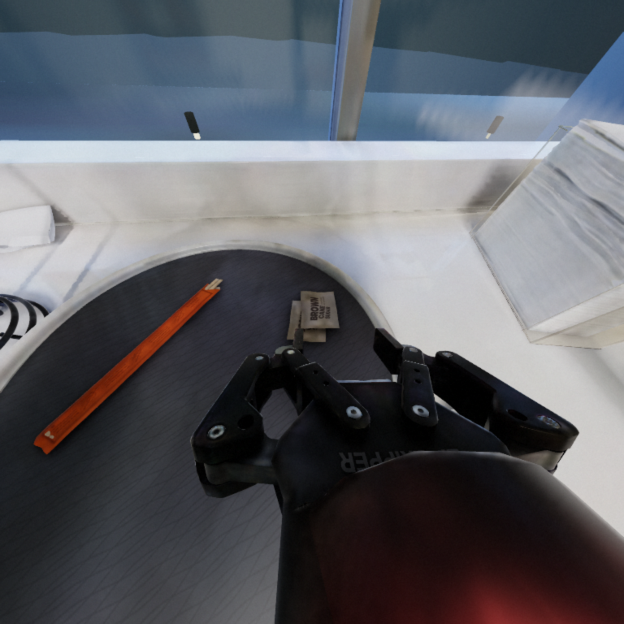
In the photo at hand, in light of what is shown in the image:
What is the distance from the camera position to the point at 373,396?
8.5cm

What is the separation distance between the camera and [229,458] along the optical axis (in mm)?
64

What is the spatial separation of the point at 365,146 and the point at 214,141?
29.9cm

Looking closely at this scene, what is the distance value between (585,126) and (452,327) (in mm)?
316

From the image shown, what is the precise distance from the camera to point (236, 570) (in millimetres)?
141

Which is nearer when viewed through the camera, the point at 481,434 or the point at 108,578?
the point at 481,434

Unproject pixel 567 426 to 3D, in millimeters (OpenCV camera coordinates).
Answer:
(95, 42, 69)

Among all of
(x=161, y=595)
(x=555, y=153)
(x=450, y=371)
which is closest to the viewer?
(x=450, y=371)

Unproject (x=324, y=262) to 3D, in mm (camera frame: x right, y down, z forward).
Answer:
(20, -80, 301)

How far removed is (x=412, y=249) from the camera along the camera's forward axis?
0.374 metres

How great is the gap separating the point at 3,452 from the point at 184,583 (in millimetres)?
205

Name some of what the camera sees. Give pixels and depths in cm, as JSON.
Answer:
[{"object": "black wire holder", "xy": [9, 330], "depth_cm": 22.2}, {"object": "paper napkin", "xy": [36, 225], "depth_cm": 33.3}, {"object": "sugar packet", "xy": [321, 309], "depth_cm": 25.5}, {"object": "clear towel holder", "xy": [579, 327], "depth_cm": 22.9}]

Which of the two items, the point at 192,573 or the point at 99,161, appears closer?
the point at 192,573

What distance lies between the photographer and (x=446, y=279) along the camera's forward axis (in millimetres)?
334

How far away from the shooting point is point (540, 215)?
0.943 feet

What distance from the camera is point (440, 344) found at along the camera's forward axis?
267 mm

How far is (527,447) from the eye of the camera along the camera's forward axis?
70 mm

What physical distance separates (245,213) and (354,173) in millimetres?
236
